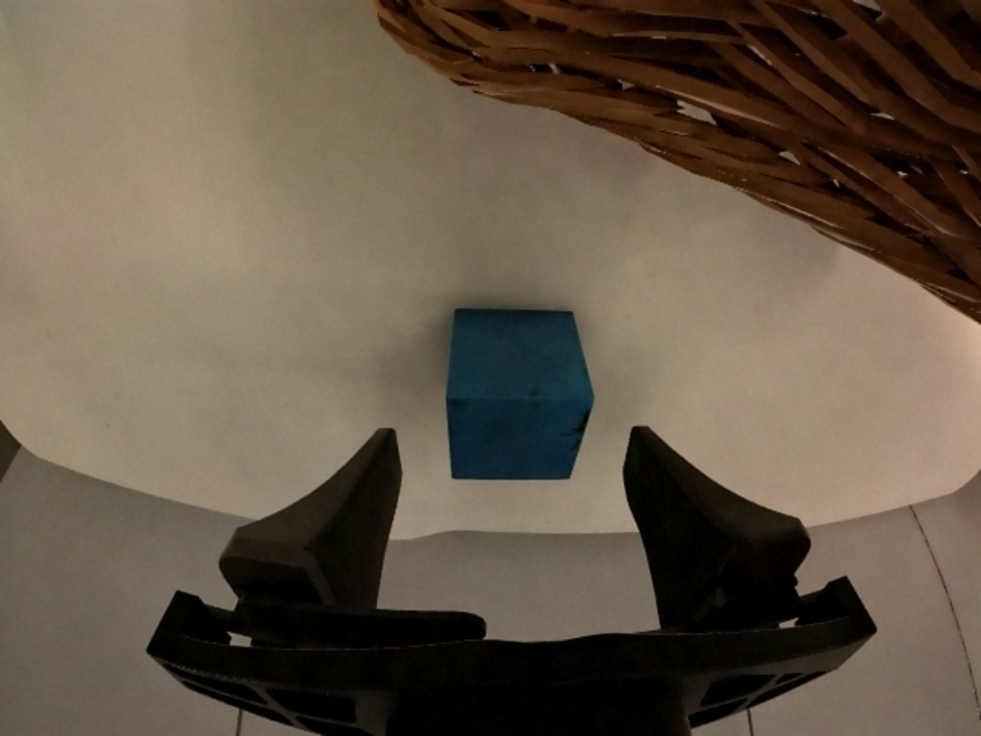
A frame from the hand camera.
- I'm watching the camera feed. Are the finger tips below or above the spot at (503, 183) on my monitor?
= below
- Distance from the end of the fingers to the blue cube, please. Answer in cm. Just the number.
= 3
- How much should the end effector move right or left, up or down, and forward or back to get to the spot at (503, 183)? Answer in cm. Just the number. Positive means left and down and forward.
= (+0, -9, +4)
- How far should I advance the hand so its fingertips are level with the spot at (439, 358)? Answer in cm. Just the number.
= 6
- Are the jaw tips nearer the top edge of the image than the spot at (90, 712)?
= yes
